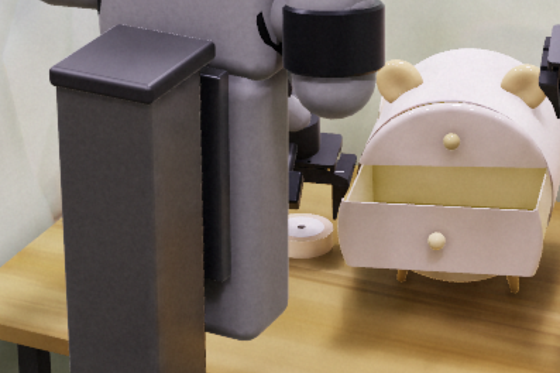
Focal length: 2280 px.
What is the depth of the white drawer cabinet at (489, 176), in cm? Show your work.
Physical size ≈ 23.4 cm
Edge pixels: (365, 145), (557, 194)
Size in pixels = √((557 − 365)² + (194 − 145)²) = 198 px
Depth = focal length × physical size / size in pixels = 2280 × 23.4 / 198 = 269.5 cm
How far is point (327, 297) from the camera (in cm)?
269.6
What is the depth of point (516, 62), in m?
2.713
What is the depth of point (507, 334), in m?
2.606
